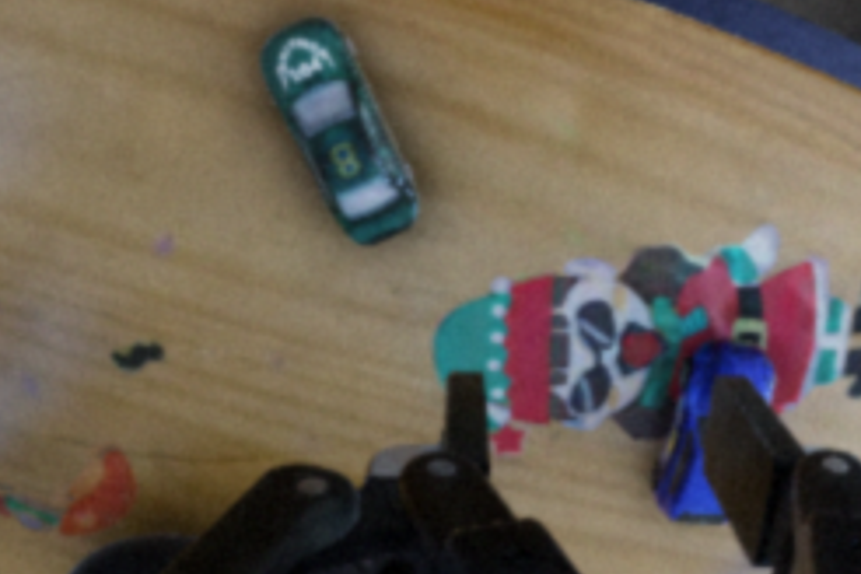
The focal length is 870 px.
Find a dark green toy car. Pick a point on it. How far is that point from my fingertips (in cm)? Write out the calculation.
Where the fingertips would meet: pixel (594, 416), depth ~ 17.2 cm
Dark green toy car: pixel (323, 99), depth ~ 25.1 cm
Ahead = object depth - fingertip depth = 25.1 - 17.2 = 7.9 cm
Right of the fingertips ~ -6.6 cm
Down from the fingertips ~ -8.3 cm
Straight-line distance = sqrt(ahead**2 + right**2 + down**2) = sqrt(7.9**2 + (-6.6)**2 + (-8.3)**2) = 13.2 cm
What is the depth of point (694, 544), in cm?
32.9
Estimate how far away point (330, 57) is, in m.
0.247
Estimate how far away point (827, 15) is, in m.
1.127
